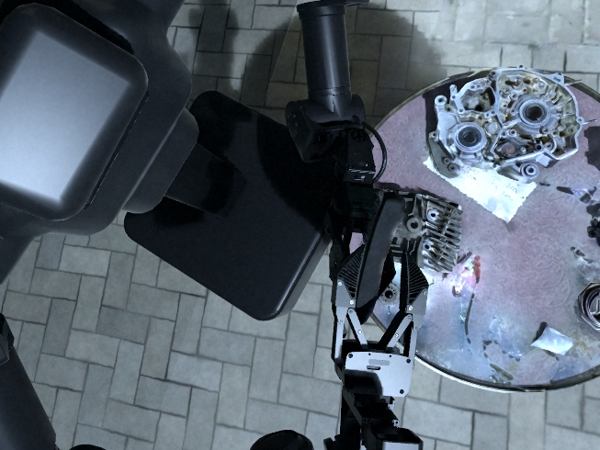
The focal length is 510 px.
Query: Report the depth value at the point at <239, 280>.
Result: Somewhere near 1.60 m.
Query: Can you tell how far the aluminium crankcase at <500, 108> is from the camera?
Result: I'd estimate 0.91 m.
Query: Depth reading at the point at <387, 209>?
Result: Depth: 0.60 m.
